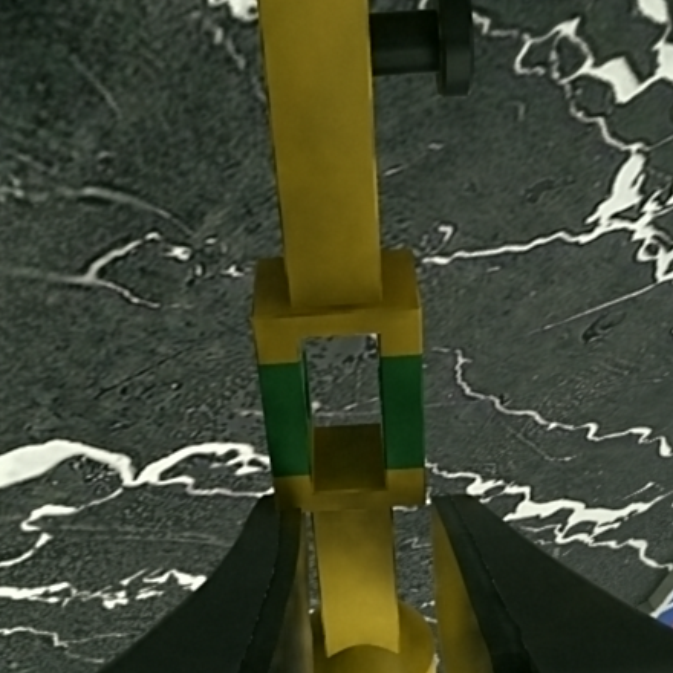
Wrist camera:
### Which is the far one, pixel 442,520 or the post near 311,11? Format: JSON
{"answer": "pixel 442,520"}

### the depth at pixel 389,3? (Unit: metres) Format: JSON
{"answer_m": 0.19}

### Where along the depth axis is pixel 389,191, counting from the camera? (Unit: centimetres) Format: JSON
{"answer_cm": 22}

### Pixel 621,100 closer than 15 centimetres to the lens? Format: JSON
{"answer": false}

